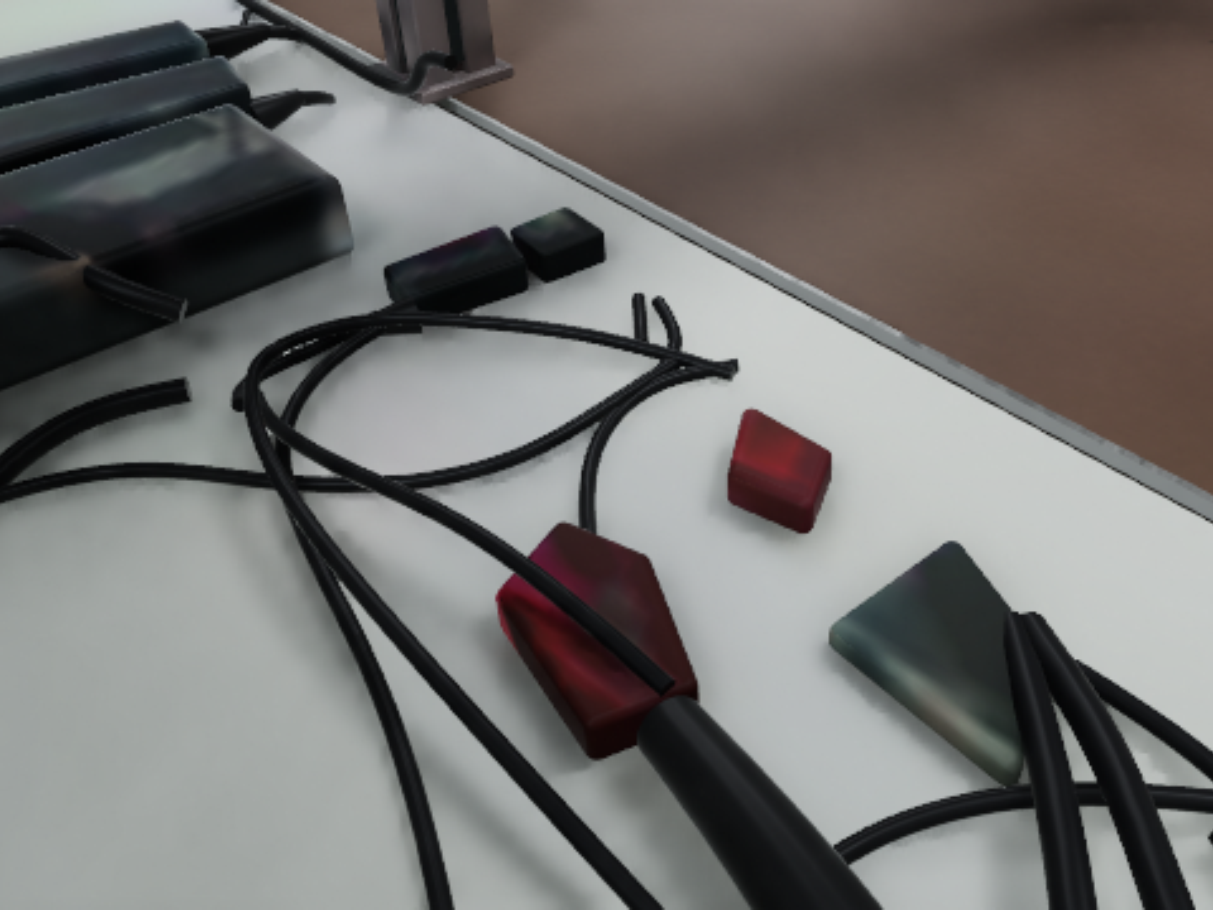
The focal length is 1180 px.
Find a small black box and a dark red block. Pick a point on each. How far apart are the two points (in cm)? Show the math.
Small black box: pixel (539, 243), depth ≈ 41.9 cm
Dark red block: pixel (779, 456), depth ≈ 31.6 cm
Gap across the image ≈ 10.4 cm
Depth gap = 41.9 - 31.6 = 10.3 cm
Distance = √(gap across the image² + depth gap²) = √(10.4² + 10.3²) = 14.6 cm
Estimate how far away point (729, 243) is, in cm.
43.4
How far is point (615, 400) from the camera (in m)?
0.350
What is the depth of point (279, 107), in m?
0.522
